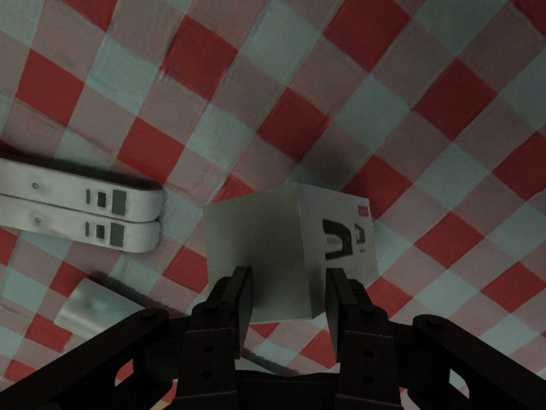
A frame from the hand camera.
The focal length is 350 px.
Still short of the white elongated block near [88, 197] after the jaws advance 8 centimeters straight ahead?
yes
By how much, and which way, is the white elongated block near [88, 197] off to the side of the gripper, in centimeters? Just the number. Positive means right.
-15.5
